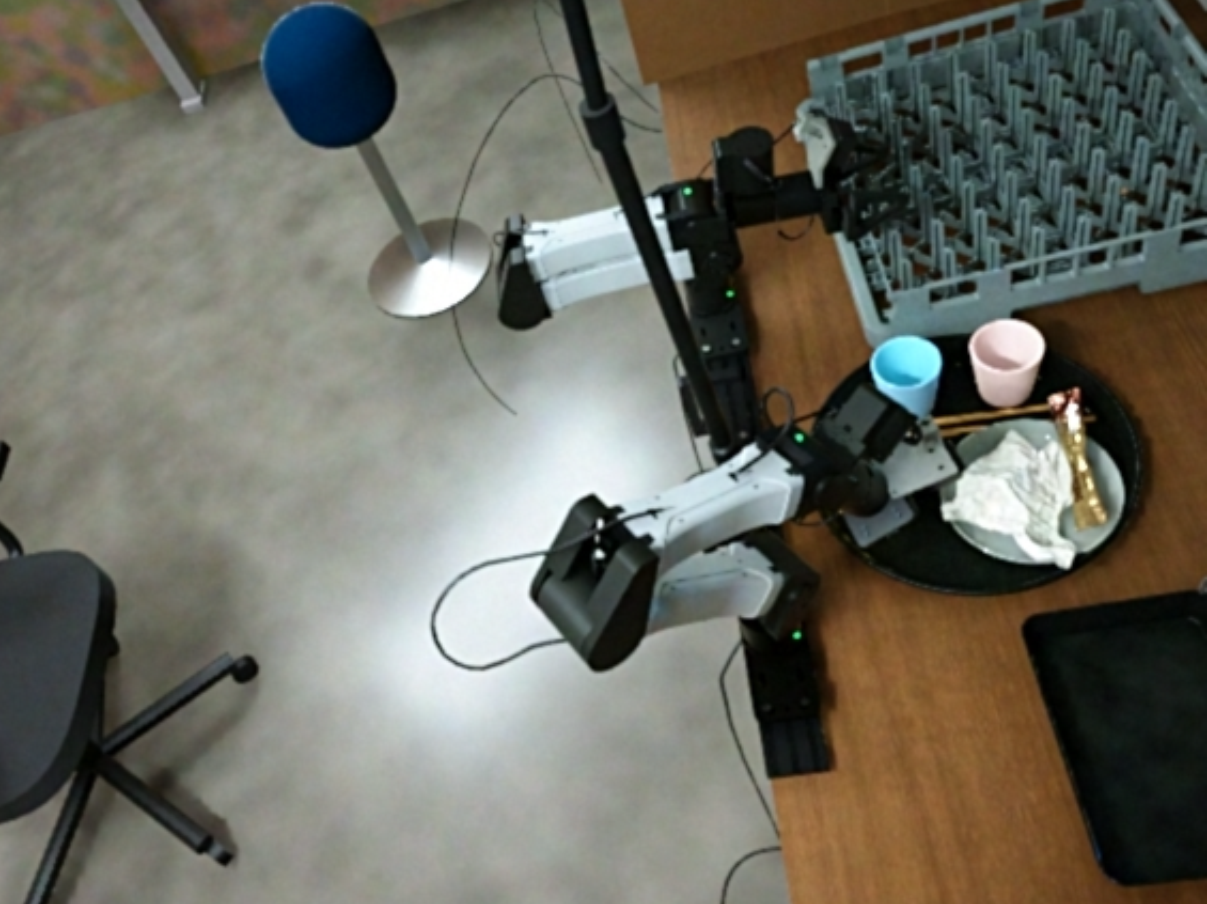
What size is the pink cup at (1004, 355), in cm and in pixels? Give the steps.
True span ≈ 10.0 cm
Edge pixels: (989, 402), (1016, 321)
Span in pixels = √((1016 − 989)² + (402 − 321)²) = 85 px
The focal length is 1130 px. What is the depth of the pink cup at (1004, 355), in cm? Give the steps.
Depth = focal length × true span ÷ span in pixels = 1130 × 10.0 ÷ 85 = 132.9 cm
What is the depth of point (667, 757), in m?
1.97
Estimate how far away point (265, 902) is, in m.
2.03
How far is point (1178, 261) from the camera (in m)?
1.34
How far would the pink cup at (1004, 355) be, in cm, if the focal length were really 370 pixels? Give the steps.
Depth = focal length × true span ÷ span in pixels = 370 × 10.0 ÷ 85 = 43.5 cm
